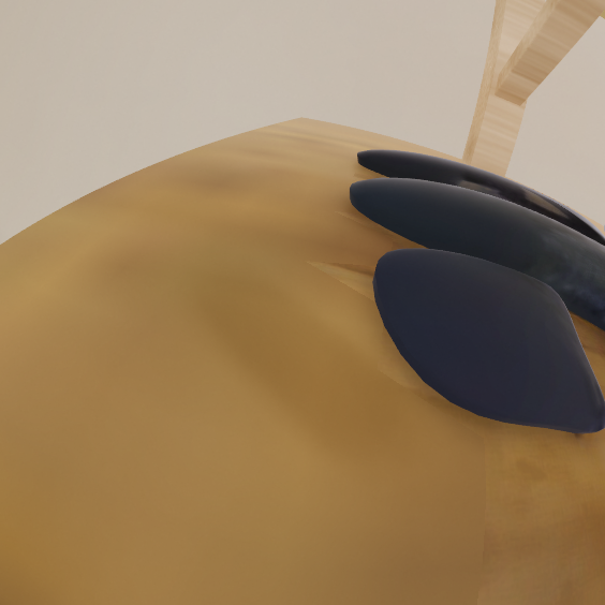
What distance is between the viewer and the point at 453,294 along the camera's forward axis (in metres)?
0.07

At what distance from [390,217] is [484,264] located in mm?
35

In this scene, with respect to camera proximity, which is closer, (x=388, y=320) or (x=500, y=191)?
(x=388, y=320)

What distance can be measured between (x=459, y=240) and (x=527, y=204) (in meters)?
0.09

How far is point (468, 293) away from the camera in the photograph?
69 millimetres

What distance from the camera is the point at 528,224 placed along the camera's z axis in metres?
0.09

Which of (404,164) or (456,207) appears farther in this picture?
(404,164)

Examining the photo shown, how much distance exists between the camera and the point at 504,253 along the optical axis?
3.42 inches

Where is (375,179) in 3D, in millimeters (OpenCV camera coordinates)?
(31, -51, 123)

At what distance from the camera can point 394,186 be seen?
11.2cm

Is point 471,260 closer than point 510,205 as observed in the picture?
Yes

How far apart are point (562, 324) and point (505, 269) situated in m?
0.03

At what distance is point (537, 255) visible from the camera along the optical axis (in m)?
0.08

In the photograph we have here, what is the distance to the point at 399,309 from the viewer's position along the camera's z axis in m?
0.07

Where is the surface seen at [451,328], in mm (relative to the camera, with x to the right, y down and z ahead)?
(30, 6, 60)

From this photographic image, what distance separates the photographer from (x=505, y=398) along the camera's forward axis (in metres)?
0.05
